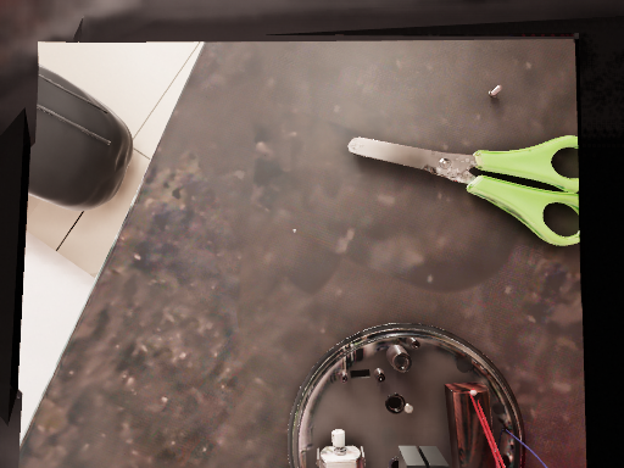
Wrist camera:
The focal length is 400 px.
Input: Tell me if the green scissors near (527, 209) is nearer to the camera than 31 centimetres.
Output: Yes.
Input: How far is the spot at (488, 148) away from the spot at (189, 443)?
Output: 21.9 centimetres or so.
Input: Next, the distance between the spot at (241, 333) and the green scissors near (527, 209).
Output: 15.9 centimetres or so.
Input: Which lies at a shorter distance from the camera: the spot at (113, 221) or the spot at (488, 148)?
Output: The spot at (488, 148), I think.
